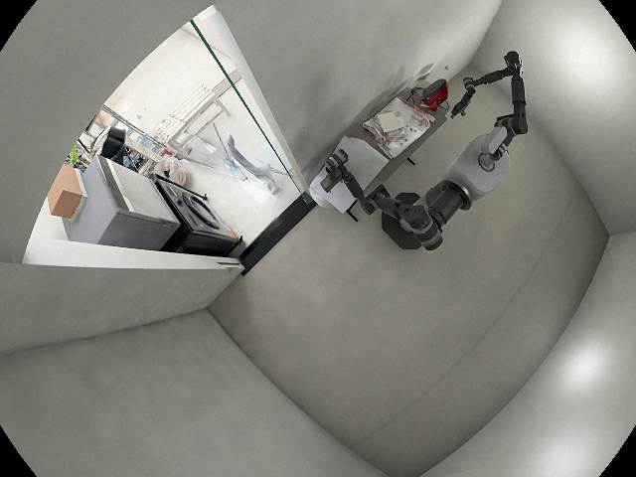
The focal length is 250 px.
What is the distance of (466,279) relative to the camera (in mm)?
2233

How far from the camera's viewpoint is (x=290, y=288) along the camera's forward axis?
241.6 cm

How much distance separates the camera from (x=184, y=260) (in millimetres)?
1527

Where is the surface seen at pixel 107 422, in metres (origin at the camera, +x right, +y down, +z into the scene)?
(-1.046, 0.918, 0.707)

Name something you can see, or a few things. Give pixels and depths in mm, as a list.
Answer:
- steam iron (440,91): 1368 mm
- folded cream towel (396,121): 1478 mm
- white slatted bench (193,113): 2288 mm
- green edged glass panel (214,26): 477 mm

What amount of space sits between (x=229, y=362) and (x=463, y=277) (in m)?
2.407

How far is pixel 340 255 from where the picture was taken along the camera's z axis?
7.869 ft

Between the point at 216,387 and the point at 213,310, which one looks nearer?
the point at 216,387

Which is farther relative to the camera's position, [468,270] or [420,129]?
[468,270]

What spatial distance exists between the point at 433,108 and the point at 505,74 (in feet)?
2.116

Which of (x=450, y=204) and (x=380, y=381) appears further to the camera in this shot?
(x=380, y=381)

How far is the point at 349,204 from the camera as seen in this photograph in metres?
1.576

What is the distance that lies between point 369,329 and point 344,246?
0.833 metres

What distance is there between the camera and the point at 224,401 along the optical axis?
157.5cm

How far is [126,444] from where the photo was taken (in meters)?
0.696

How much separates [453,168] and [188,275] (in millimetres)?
1682

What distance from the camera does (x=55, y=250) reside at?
0.589 meters

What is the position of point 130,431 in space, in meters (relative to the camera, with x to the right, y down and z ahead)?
(-0.968, 0.999, 0.780)
